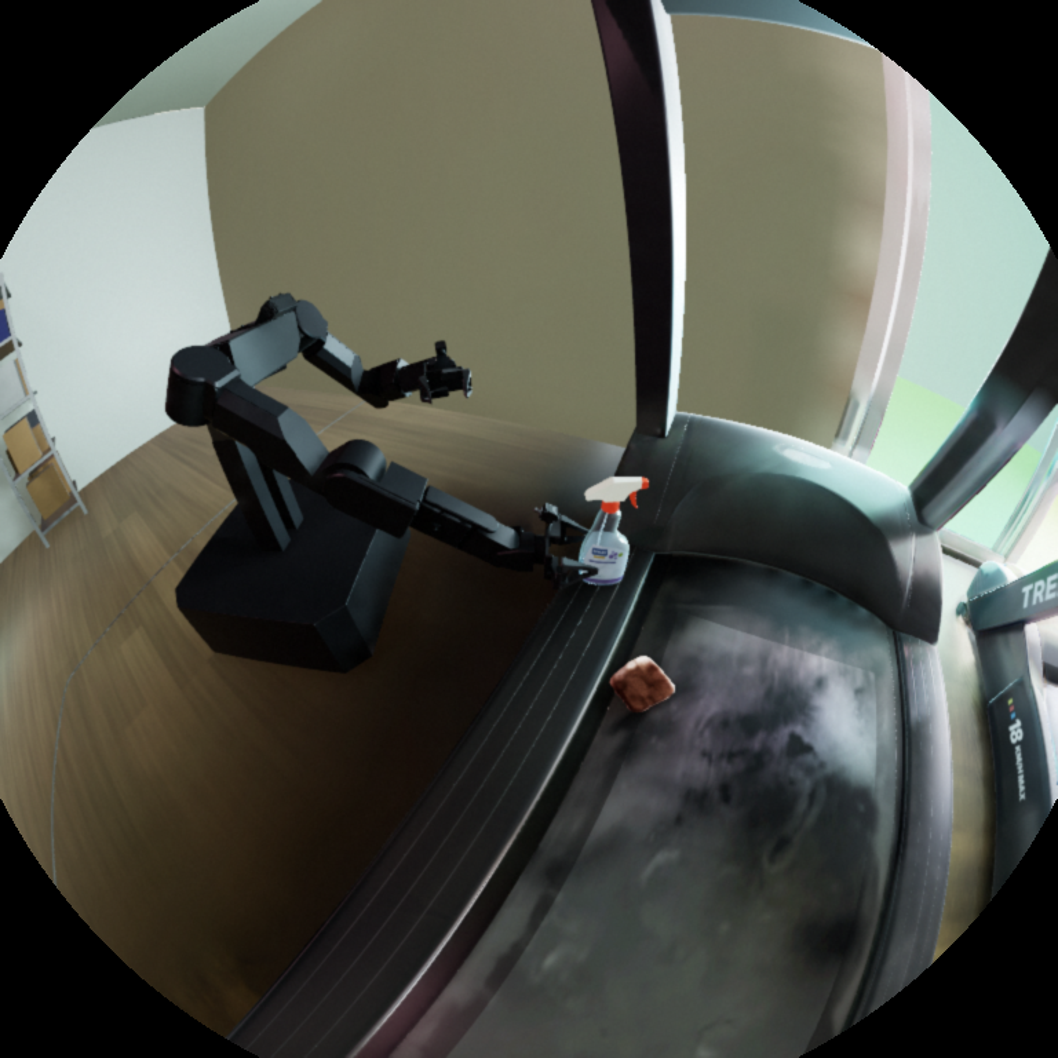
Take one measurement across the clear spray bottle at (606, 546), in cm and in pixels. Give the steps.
Actual size ≈ 8.7 cm
Opposite edges: (583, 543), (627, 550)
Size in the image = √((627 − 583)² + (550 − 543)²) = 45 px
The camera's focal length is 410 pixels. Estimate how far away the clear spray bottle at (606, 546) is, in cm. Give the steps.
Distance = focal length × actual size / size in the image = 410 × 8.7 / 45 = 79.3 cm
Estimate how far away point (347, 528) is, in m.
1.049
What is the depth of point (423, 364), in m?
1.051
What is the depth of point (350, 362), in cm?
100.5
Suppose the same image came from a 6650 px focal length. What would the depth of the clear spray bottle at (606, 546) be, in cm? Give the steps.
Distance = focal length × actual size / size in the image = 6650 × 8.7 / 45 = 1285.7 cm
